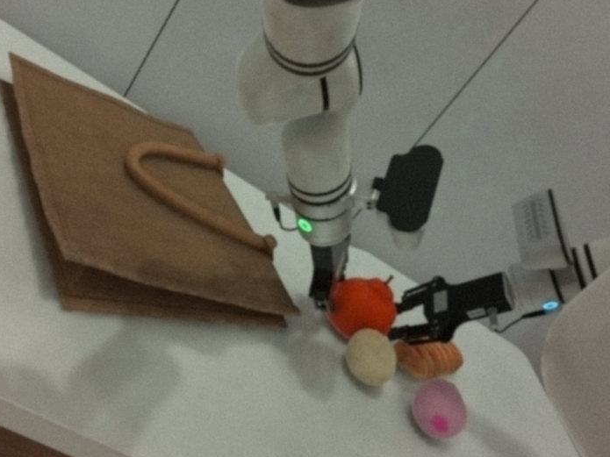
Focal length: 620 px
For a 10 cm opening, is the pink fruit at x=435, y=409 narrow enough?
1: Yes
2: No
1
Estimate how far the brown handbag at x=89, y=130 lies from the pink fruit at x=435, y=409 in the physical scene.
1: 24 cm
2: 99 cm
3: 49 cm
3
